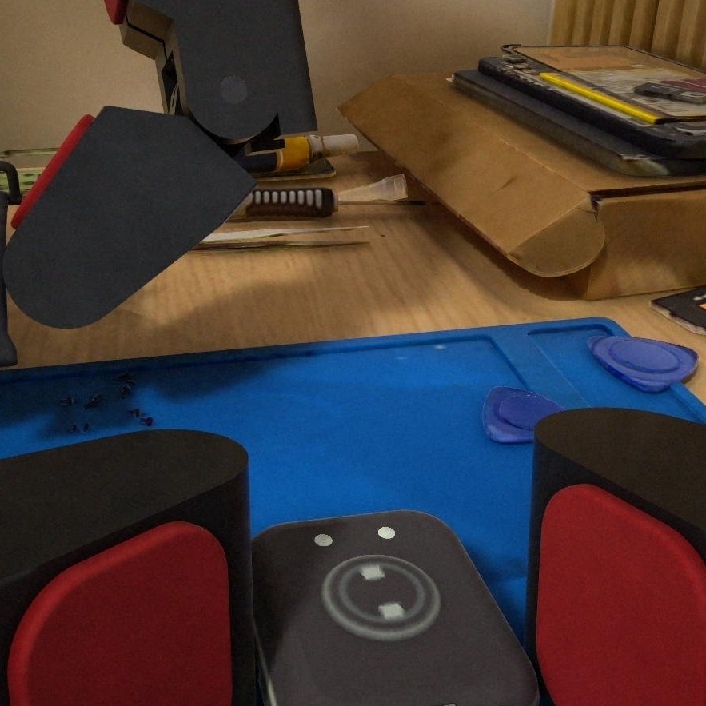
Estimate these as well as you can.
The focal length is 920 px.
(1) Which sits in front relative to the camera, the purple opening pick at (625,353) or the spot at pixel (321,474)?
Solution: The spot at pixel (321,474) is nearer.
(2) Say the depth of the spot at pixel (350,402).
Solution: Close to 24 cm.
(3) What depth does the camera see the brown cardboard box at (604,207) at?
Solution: About 29 cm.
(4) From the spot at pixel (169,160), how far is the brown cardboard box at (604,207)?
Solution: It's about 15 cm.
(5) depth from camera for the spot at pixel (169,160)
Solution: Roughly 20 cm.
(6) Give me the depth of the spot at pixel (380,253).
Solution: I'd say 34 cm.
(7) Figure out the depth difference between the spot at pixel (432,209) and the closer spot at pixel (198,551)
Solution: Around 27 cm deeper.
